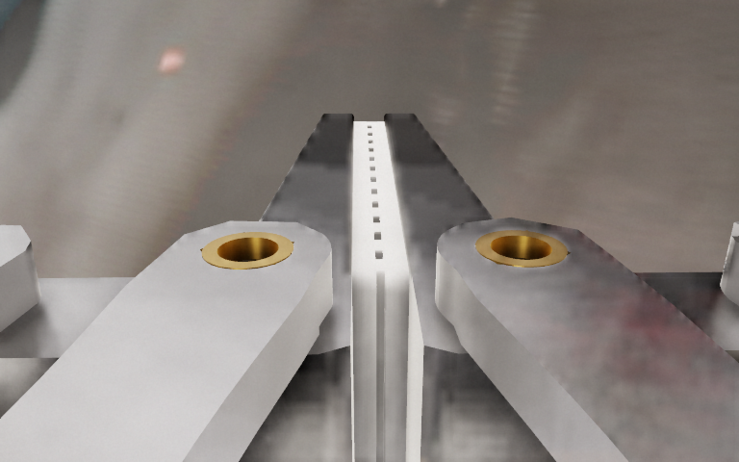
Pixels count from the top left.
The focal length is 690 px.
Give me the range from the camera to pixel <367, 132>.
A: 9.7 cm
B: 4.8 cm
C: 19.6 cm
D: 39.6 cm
A: 9.7 cm

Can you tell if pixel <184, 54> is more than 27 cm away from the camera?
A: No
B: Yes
A: No

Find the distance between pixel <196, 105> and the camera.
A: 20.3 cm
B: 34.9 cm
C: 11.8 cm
A: 20.3 cm

